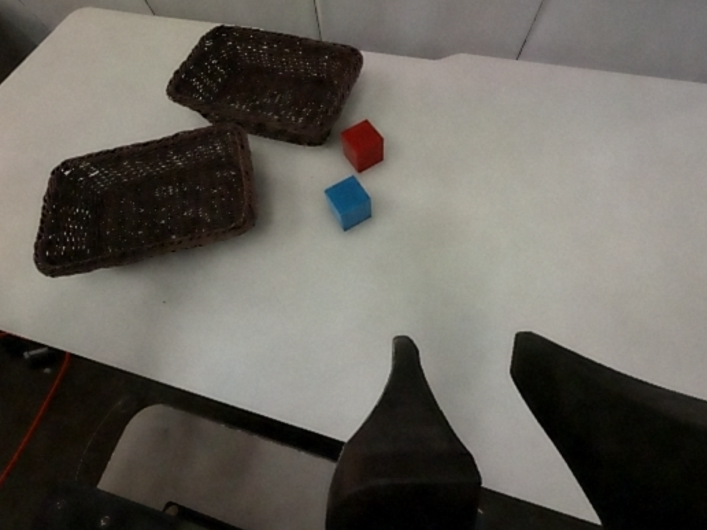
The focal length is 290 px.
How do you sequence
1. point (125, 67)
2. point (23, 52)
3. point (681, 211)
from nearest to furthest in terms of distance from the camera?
point (681, 211)
point (125, 67)
point (23, 52)

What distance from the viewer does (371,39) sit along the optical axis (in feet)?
1.915

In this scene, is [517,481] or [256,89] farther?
[256,89]

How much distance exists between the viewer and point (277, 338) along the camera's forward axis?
39.1 centimetres

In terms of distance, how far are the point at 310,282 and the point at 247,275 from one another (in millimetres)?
94

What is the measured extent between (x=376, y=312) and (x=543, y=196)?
0.315 metres

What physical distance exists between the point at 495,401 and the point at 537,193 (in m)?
0.312

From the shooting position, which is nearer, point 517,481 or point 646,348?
point 517,481

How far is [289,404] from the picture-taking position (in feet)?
1.186

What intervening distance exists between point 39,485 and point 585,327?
1.675 m

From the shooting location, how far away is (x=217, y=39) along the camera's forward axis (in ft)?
1.737

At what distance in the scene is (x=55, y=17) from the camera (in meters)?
0.769

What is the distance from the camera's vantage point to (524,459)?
0.319 m

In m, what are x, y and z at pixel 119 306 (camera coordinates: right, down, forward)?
(-0.334, 0.059, 0.428)

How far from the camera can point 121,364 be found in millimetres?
398

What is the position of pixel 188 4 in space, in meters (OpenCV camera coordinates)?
(-0.354, -0.560, 0.629)

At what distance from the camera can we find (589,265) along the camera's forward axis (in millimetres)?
388
